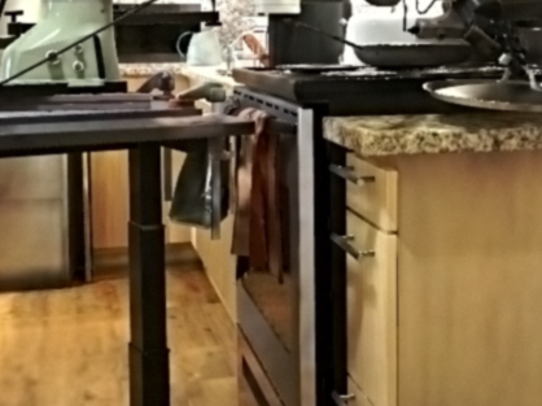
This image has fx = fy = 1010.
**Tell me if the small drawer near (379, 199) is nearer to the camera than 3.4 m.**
yes

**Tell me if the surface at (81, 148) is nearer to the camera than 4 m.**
yes

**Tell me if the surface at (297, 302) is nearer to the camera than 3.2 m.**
yes

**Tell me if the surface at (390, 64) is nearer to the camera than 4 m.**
yes

